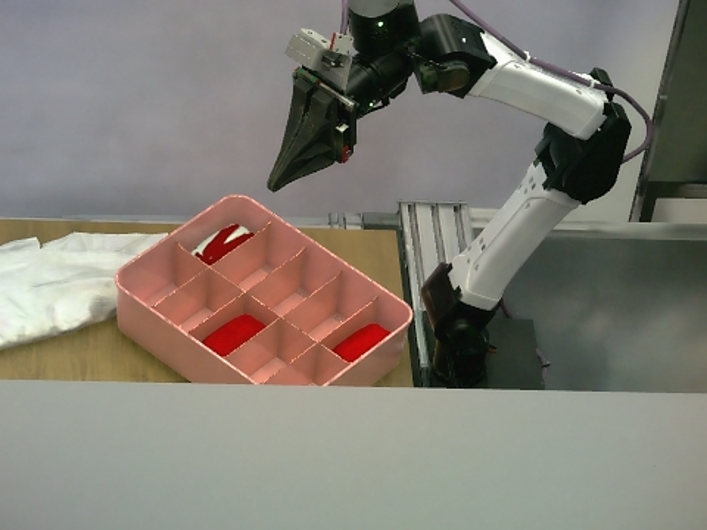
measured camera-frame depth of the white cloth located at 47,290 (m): 3.75
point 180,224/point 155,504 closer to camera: point 155,504
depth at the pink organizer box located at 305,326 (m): 3.75
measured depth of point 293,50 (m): 3.24
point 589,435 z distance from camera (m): 2.48
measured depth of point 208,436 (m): 2.45
